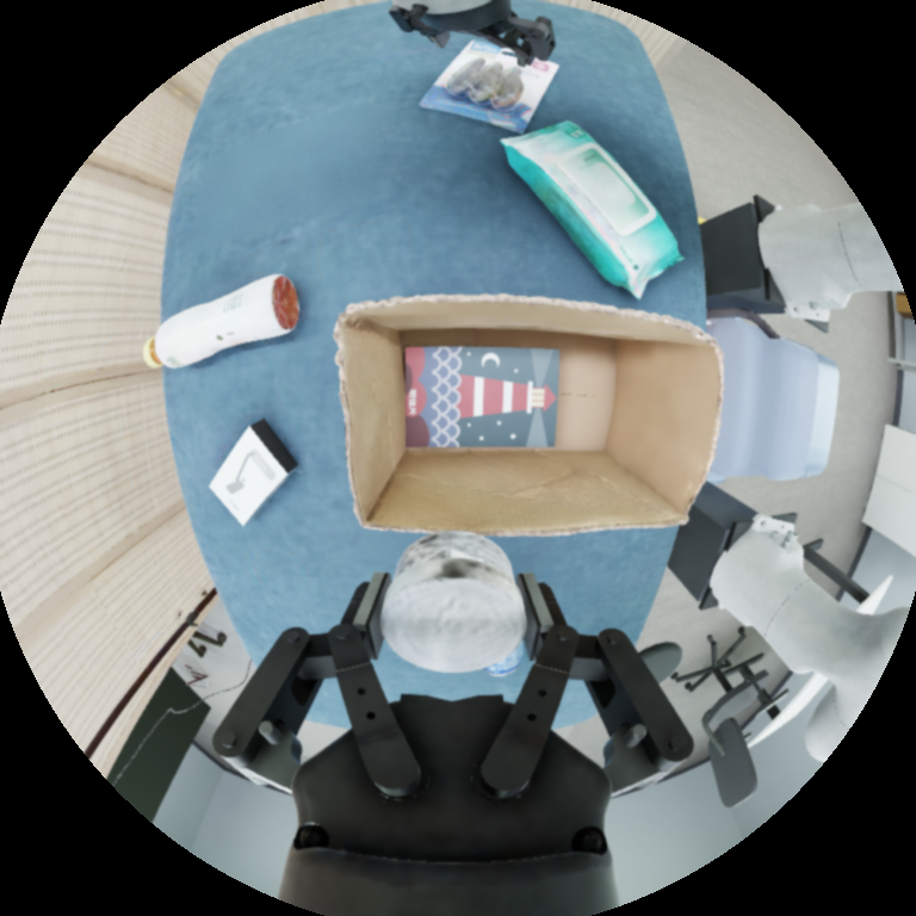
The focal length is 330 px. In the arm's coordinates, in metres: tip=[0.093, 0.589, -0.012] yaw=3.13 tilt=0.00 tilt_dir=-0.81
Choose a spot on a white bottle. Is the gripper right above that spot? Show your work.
White bottle: at (268, 313)
Where the gripper would land: (454, 577)
Offset right in the image ≈ -0.166 m
Offset up in the image ≈ 0.157 m
Image right, in the arm's axes = (cos(yaw), sin(yaw)) = (cos(3.13), sin(3.13)) = (-1.000, 0.012)
Image up, in the arm's axes = (-sin(yaw), cos(yaw)) = (-0.012, -1.000)
Move = offset right × image right + offset up × image up = -0.166 × (-1.000, 0.012) + 0.157 × (-0.012, -1.000) = (0.164, -0.159) m
Target = tip + move = (0.093, 0.589) + (0.164, -0.159) = (0.257, 0.430) m
Length of the move = √(0.164² + (-0.159)²) = 0.228 m
Lined up (within 0.02 m)? 0.228 ≥ 0.02, so no
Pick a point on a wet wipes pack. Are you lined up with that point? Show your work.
Wet wipes pack: at (567, 155)
Where the gripper would land: (454, 577)
Offset right in the image ≈ 0.105 m
Offset up in the image ≈ 0.314 m
Image right, in the arm's axes = (cos(yaw), sin(yaw)) = (cos(3.13), sin(3.13)) = (-1.000, 0.012)
Image up, in the arm's axes = (-sin(yaw), cos(yaw)) = (-0.012, -1.000)
Move = offset right × image right + offset up × image up = 0.105 × (-1.000, 0.012) + 0.314 × (-0.012, -1.000) = (-0.109, -0.313) m
Target = tip + move = (0.093, 0.589) + (-0.109, -0.313) = (-0.016, 0.276) m
Length of the move = √((-0.109)² + (-0.313)²) = 0.331 m
Lined up (within 0.02 m)? 0.331 ≥ 0.02, so no
